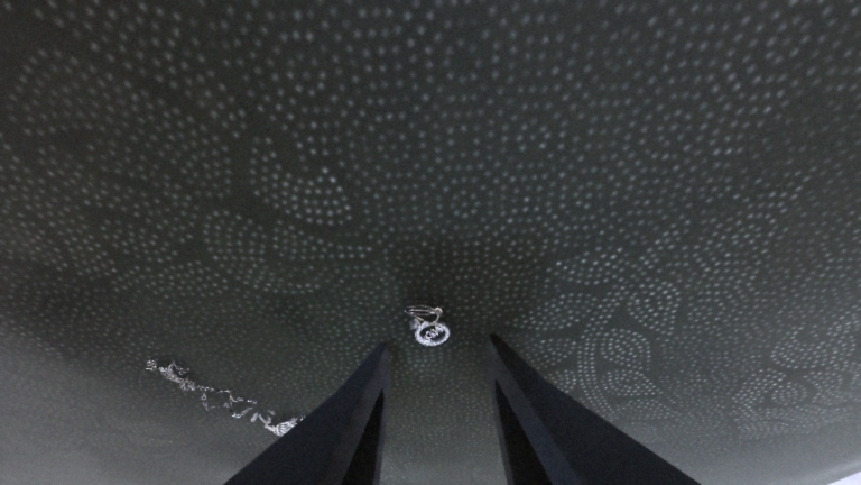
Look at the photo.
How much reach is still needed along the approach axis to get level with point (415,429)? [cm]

2.2 centimeters.

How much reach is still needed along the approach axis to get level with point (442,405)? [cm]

1.8 centimeters.

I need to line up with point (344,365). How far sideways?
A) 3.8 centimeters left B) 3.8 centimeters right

A

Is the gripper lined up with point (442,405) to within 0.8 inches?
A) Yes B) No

B

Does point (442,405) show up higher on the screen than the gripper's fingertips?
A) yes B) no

B

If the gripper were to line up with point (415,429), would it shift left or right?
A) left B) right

A

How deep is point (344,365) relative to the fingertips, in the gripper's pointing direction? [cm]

1.2 centimeters.

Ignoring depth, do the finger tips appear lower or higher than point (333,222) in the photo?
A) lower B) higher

A

